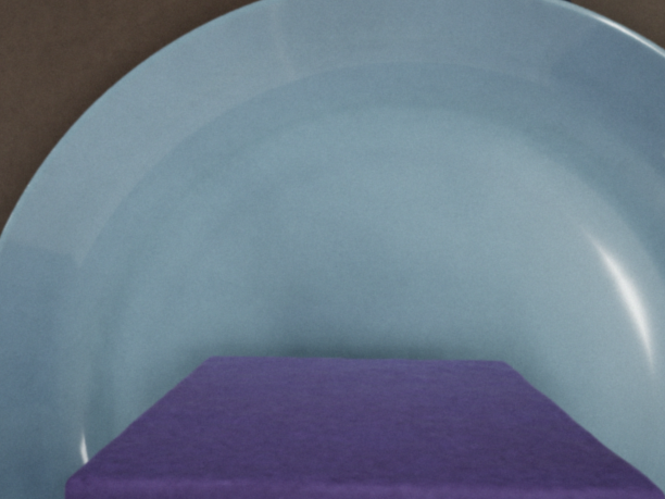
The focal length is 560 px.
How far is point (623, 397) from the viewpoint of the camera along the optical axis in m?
0.129

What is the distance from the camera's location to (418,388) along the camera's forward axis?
0.088 m

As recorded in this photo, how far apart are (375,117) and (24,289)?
8.7 cm

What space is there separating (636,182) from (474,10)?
0.174ft

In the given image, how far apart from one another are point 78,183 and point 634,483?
0.113 metres

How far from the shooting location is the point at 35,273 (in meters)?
0.123

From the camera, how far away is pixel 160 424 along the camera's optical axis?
0.070 m

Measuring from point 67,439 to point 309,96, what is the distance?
98mm

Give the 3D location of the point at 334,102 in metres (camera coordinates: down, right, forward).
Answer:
(-0.034, 0.000, 0.130)

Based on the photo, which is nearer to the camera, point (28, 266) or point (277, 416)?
point (277, 416)

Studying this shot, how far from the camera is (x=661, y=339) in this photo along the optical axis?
0.129 metres

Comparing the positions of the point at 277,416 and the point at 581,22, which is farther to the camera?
the point at 581,22

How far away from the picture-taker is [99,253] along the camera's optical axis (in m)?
0.130

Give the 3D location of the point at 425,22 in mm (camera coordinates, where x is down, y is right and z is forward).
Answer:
(-47, 19, 117)

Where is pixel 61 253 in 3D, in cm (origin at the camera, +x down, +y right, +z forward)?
(0.1, -6.0, 12.5)

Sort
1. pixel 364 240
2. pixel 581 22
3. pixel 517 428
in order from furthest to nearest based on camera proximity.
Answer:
pixel 364 240 > pixel 581 22 > pixel 517 428

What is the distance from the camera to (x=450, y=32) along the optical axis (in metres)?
0.119

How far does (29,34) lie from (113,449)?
120 mm

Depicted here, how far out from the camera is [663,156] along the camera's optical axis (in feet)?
0.396

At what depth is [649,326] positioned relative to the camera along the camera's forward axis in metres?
0.129

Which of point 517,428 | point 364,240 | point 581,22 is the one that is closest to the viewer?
point 517,428
